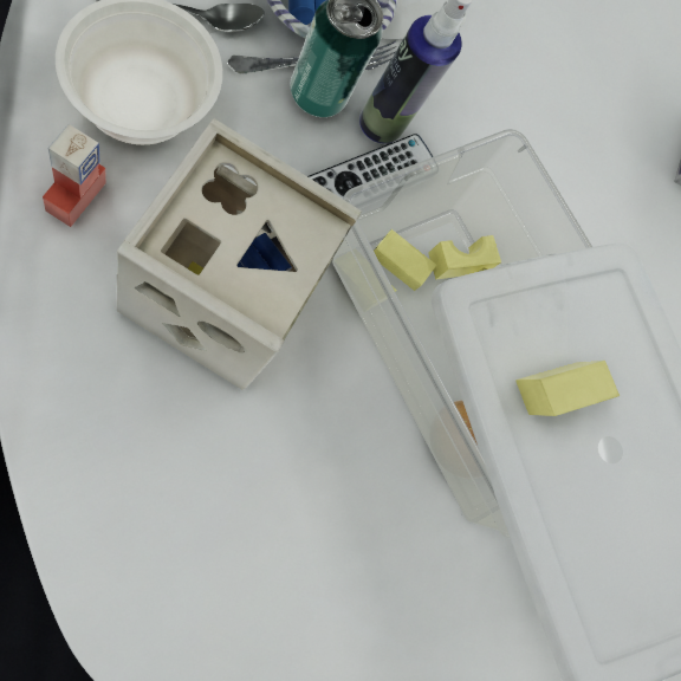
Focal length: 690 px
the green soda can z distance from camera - 24 in.
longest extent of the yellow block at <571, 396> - 3 in.
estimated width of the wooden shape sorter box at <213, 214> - 6 in.
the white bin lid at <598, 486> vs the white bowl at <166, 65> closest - The white bin lid.
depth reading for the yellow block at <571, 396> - 20 in.
